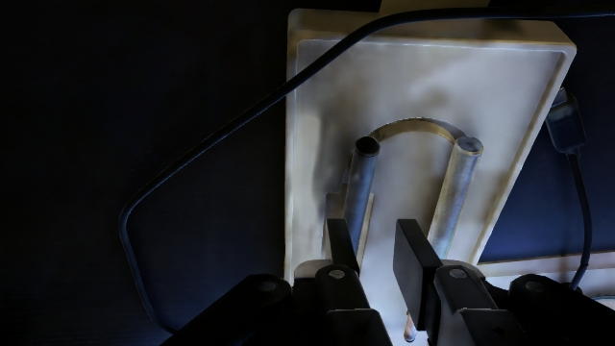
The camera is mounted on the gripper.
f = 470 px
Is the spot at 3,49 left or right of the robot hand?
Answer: left
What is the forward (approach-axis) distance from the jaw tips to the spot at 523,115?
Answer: 0.010 m
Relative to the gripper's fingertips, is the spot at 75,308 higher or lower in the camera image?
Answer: lower
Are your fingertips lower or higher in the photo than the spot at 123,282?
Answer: higher
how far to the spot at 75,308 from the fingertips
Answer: 0.201 m
